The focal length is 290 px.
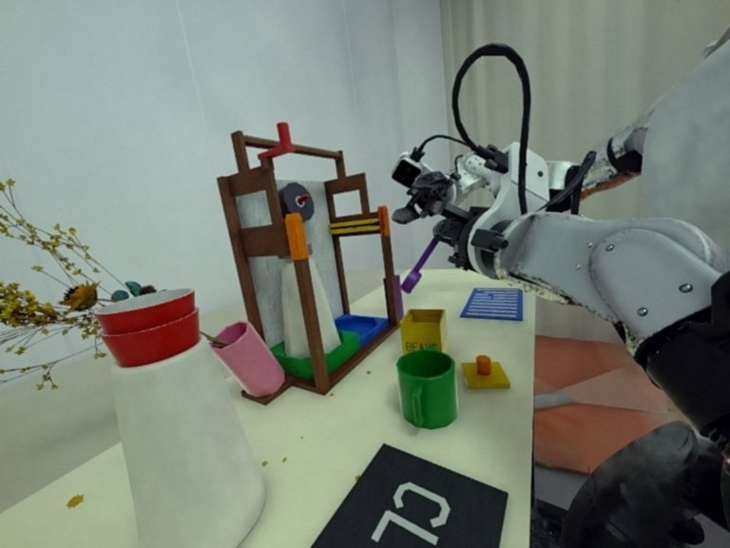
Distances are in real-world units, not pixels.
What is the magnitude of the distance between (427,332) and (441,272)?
577mm

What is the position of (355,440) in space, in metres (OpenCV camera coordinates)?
(-0.009, 0.160, 0.274)

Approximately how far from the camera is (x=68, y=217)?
0.562 m

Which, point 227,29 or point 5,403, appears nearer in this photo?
point 5,403

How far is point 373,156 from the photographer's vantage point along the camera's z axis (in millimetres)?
1591

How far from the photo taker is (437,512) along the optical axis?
0.198 metres

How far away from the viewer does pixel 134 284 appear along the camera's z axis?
0.964 ft

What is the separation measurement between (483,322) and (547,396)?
47.59 inches

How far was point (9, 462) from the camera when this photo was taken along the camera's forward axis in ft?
1.004

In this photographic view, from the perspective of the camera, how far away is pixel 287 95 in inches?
41.39

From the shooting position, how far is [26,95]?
1.690ft

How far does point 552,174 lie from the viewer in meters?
0.465

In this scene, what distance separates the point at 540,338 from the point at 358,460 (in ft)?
6.855

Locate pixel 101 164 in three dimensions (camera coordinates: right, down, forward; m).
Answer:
(-0.557, -0.232, 0.603)

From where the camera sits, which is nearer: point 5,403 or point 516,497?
point 516,497

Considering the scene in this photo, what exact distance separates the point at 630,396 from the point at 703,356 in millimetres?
1697

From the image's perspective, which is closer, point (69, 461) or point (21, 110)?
point (69, 461)
